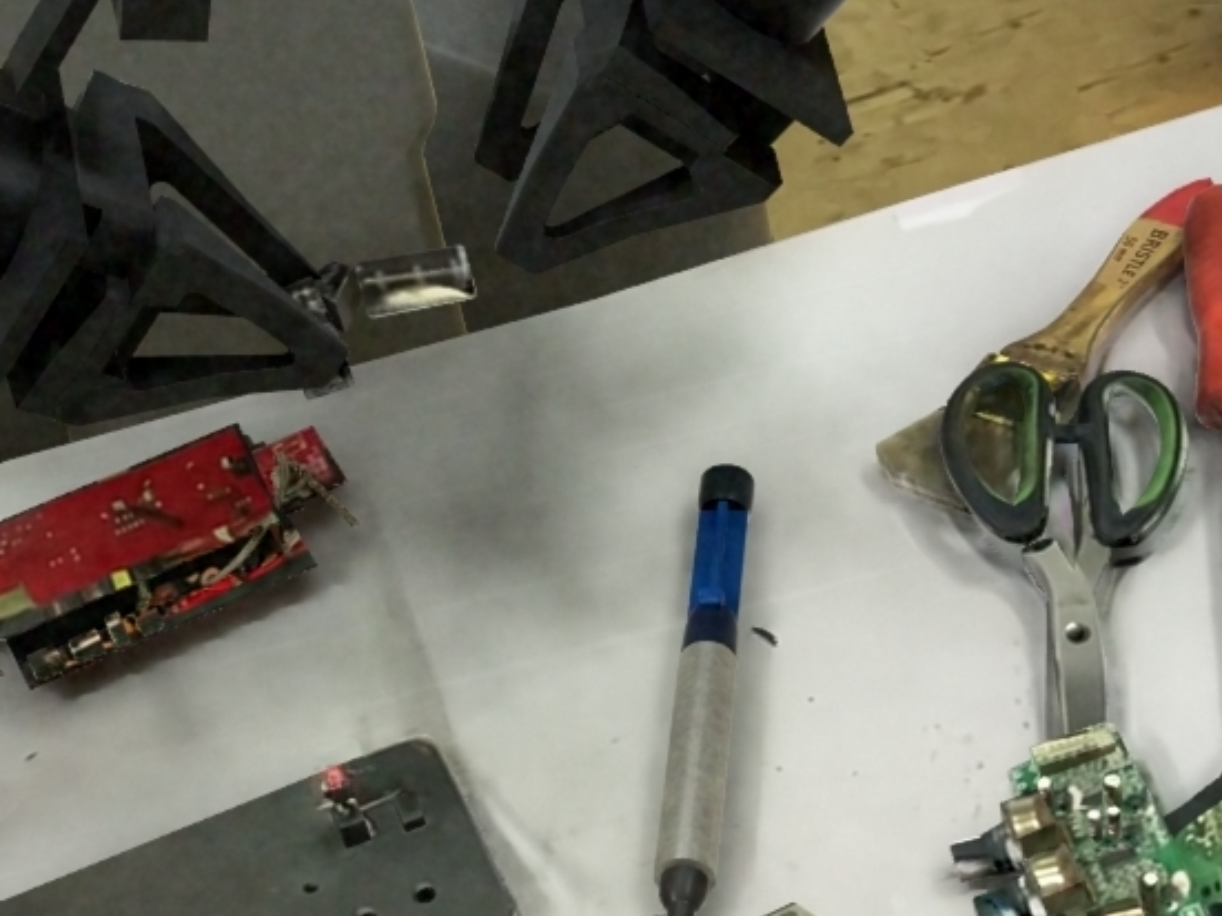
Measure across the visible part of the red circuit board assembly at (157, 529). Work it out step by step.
Physical span ≈ 5.1 cm
Edges: (130, 466), (195, 618)
Apparent span = √((195 - 130)² + (618 - 466)²) = 165 px
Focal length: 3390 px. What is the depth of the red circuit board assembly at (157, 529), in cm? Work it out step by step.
Depth = focal length · physical span / apparent span = 3390 · 5.1 / 165 = 104.8 cm
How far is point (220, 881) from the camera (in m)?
0.966
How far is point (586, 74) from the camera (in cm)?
88.0
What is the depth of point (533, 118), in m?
1.544
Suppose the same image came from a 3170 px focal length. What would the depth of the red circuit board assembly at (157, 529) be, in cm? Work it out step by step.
Depth = focal length · physical span / apparent span = 3170 · 5.1 / 165 = 98.0 cm
